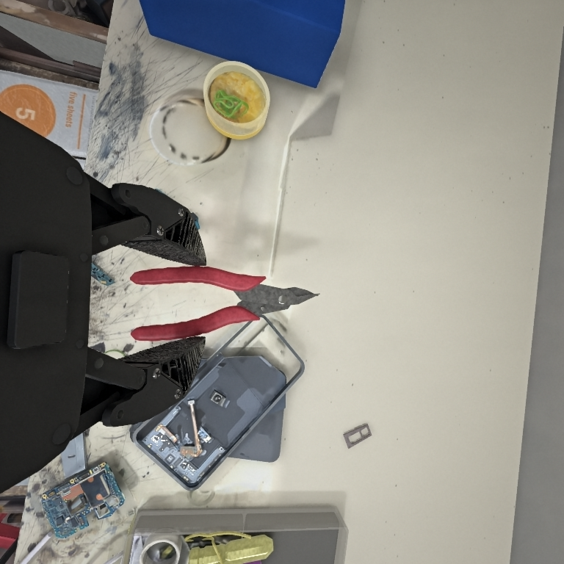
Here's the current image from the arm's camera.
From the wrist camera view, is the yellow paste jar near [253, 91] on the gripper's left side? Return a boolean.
False
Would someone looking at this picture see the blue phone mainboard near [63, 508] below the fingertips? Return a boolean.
True
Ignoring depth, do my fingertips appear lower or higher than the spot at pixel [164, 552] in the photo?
Higher
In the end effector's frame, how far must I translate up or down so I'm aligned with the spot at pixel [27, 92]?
Up by 25.2 cm
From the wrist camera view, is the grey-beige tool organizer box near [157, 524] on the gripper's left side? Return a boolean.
True
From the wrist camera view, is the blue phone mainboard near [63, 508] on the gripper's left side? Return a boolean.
True
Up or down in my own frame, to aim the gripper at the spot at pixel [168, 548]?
Down
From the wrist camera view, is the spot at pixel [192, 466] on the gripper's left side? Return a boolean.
True
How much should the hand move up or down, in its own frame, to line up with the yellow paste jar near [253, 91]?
Up by 21.5 cm
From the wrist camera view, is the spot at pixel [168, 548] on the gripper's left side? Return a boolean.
True
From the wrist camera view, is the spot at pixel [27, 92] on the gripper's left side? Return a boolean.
True
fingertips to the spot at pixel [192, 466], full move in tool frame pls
Left by 3.8 cm, down by 16.6 cm, forward by 6.4 cm
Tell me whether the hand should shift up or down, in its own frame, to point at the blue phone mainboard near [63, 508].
Down
